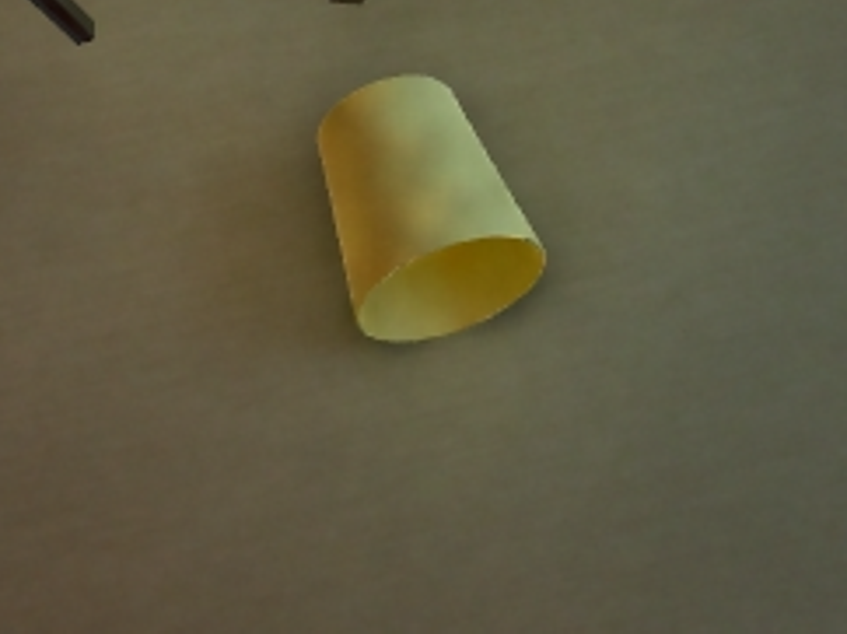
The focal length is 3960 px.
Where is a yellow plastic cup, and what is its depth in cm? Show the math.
Pixel: (407, 162)
Opposite edges: (353, 93), (469, 325)
Apparent span = sqrt((469 - 353)^2 + (325 - 93)^2) = 259 px
Actual span ≈ 10.3 cm
Distance = focal length * actual span / apparent span = 3960 * 10.3 / 259 = 157.5 cm
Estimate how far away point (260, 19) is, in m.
1.592
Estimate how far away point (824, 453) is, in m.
1.520
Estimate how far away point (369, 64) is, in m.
1.584
